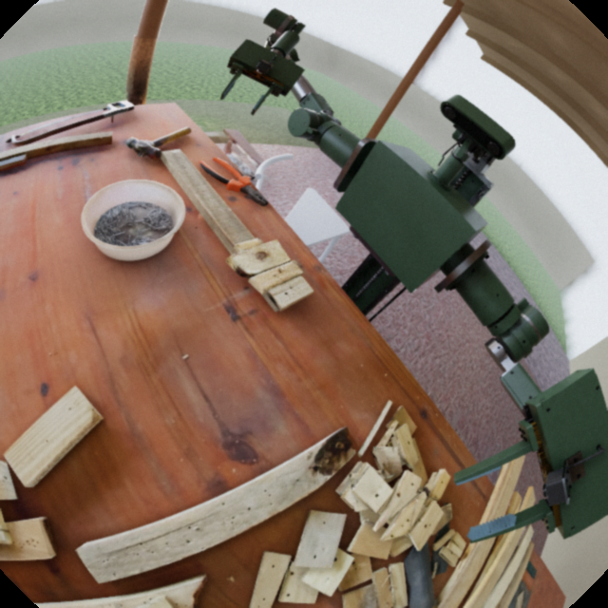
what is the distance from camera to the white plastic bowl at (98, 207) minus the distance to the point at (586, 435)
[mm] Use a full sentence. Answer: The difference in camera distance, the white plastic bowl at (98, 207) minus the point at (586, 435), is 225 mm.
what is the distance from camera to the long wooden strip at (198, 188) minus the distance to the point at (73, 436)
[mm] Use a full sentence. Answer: The difference in camera distance, the long wooden strip at (198, 188) minus the point at (73, 436), is 285 mm.
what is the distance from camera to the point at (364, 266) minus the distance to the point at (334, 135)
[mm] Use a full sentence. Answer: The difference in camera distance, the point at (364, 266) minus the point at (334, 135), is 334 mm.
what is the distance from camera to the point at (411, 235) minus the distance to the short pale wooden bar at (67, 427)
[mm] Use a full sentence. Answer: The difference in camera distance, the point at (411, 235) minus the short pale wooden bar at (67, 427), is 326 mm.
